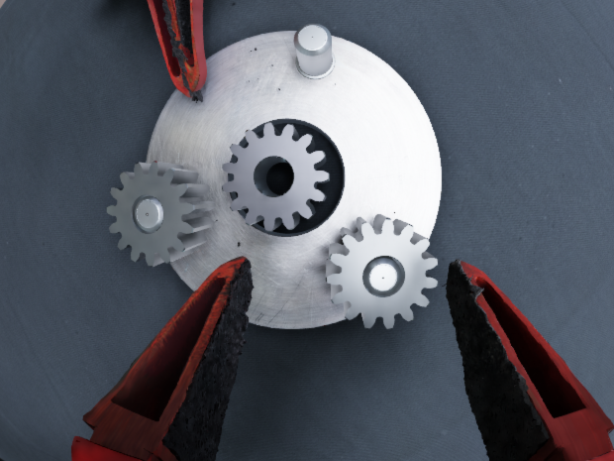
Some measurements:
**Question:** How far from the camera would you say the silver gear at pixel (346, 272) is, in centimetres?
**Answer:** about 12.2 centimetres

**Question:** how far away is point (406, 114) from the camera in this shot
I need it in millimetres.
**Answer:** about 138 millimetres

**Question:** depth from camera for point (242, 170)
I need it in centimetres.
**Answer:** about 12.8 centimetres

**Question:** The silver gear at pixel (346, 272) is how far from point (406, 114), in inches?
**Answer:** about 2.9 inches

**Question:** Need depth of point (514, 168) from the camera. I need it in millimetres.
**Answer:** about 144 millimetres

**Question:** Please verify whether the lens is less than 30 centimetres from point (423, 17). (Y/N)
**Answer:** Y

